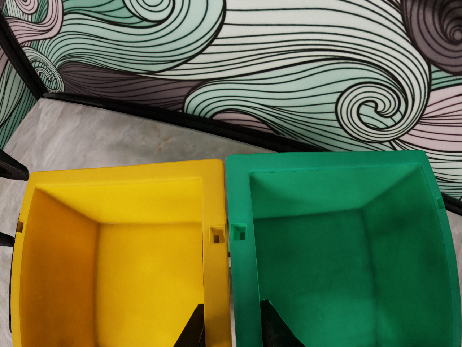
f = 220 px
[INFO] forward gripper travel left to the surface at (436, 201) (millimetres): 6
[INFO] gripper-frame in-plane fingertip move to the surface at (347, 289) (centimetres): 8.7 right / 3.7 down
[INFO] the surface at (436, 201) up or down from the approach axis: up
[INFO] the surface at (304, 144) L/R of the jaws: right
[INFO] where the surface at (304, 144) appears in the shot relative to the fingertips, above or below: above
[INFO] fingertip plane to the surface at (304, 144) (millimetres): 260
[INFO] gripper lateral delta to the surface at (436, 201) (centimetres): 11.1 right
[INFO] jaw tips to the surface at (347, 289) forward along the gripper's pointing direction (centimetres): 3.2
